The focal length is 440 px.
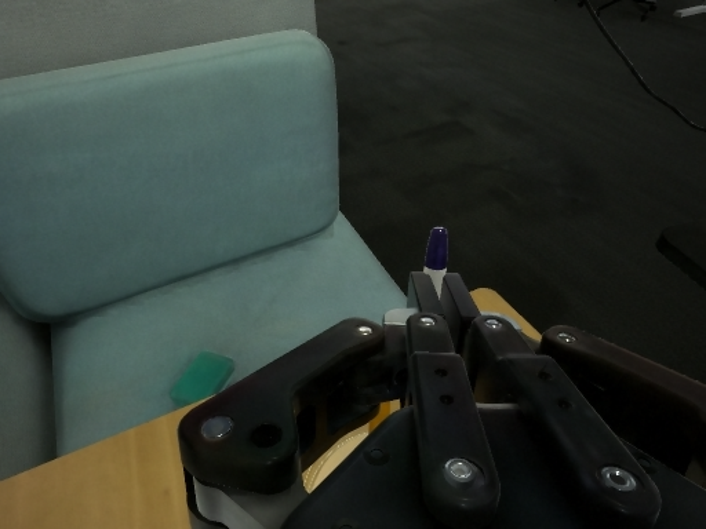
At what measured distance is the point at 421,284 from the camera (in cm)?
15.5

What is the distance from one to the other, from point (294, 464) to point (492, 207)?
1.853 meters

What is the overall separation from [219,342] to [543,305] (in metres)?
1.074

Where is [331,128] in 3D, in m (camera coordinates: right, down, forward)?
(-0.038, -0.245, 0.795)

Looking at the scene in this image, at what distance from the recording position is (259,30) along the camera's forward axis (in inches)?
29.97

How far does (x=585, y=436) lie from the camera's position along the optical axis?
8.0cm

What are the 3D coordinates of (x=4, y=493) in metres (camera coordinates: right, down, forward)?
(-0.239, 0.158, 0.303)

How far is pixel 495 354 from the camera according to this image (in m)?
0.111

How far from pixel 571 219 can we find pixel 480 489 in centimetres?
189.3

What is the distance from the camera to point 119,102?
612mm

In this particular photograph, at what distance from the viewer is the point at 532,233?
1.690 m

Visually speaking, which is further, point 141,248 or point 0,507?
point 141,248

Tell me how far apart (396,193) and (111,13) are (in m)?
1.368

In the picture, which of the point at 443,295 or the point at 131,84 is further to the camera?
the point at 131,84

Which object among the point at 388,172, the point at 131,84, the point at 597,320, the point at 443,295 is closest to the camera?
the point at 443,295

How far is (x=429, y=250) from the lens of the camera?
0.160 metres

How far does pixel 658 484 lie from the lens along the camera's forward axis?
0.259 ft

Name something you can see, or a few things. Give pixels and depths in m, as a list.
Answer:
- pen (440, 248): 0.158 m
